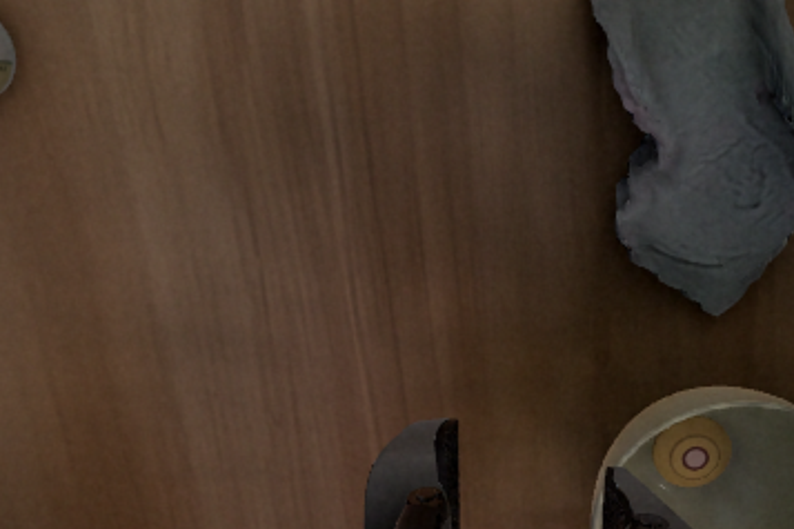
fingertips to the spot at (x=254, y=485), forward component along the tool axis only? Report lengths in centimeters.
roughly 11.6 cm
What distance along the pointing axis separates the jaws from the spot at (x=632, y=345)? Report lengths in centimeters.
roughly 11.1 cm
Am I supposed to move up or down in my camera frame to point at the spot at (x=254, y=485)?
down
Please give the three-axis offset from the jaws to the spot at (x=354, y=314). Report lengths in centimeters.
7.6 cm to the left; 2.8 cm up; 11.0 cm forward
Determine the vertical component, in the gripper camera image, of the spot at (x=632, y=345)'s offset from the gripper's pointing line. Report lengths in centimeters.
1.3 cm up
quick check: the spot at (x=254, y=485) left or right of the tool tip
left
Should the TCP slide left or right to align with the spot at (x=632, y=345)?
right
